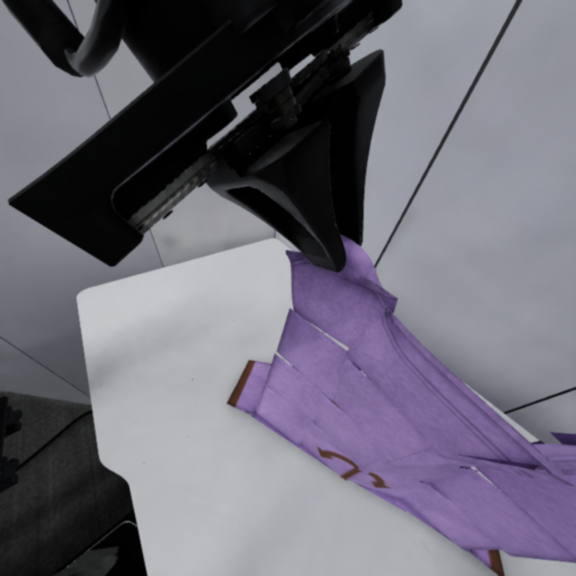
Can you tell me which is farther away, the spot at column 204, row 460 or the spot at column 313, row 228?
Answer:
In terms of distance to the camera, between the spot at column 204, row 460 and the spot at column 313, row 228 the larger belongs to the spot at column 204, row 460.
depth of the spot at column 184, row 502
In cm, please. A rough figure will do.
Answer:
Relative to the camera, the spot at column 184, row 502 sits at a depth of 26 cm.
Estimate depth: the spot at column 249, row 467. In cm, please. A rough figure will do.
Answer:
The estimated depth of the spot at column 249, row 467 from the camera is 29 cm.
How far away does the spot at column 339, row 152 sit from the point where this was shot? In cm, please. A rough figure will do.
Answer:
The distance from the camera to the spot at column 339, row 152 is 8 cm.
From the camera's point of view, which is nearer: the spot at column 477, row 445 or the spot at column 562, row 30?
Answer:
In the comparison between the spot at column 477, row 445 and the spot at column 562, row 30, the closer to the camera is the spot at column 477, row 445.
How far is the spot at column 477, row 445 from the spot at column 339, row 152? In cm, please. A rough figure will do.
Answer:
The distance from the spot at column 477, row 445 to the spot at column 339, row 152 is 15 cm.
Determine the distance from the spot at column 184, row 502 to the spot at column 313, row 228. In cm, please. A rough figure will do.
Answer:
The segment joining the spot at column 184, row 502 and the spot at column 313, row 228 has a length of 38 cm.
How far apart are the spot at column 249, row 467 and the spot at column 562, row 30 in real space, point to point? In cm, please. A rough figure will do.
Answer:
From the spot at column 249, row 467 to the spot at column 562, row 30 it is 69 cm.
